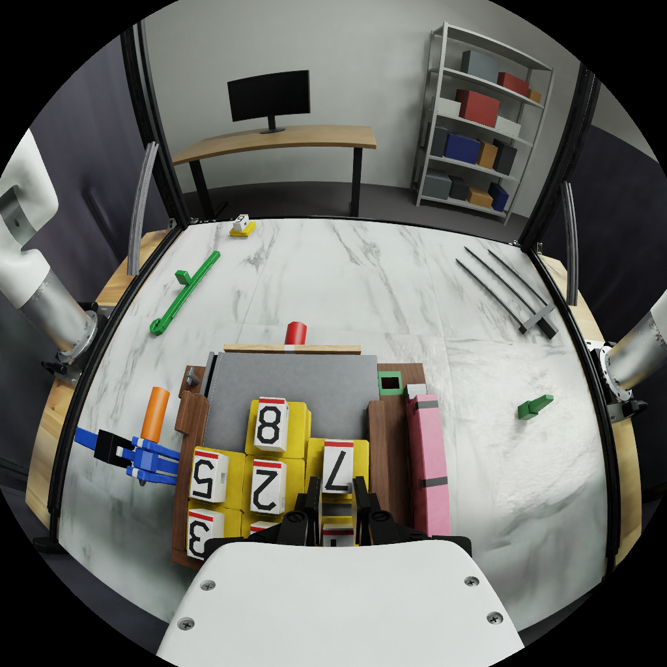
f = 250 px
Question: camera to the pink bar near 422,431 distance pls
Round it. Answer in a sentence.
Answer: The depth is 17 centimetres.

Question: What's the range from the camera to the tile near 267,485? Round it. Answer in a sentence.
Answer: The depth is 14 centimetres.

Question: How far from the camera would you say the surface at 142,518 is? Round it. Tell me briefly.
Answer: Maybe 19 centimetres.

Question: Is the surface at 363,309 more in the foreground than the surface at 311,371? Answer yes or no.
Answer: no

Question: What's the range from the camera to the surface at 362,560? Round it. Answer in a sentence.
Answer: It's roughly 6 centimetres from the lens.

Question: In this picture, how far from the camera is the surface at 508,458? Round it. Tell me briefly.
Answer: Around 25 centimetres.

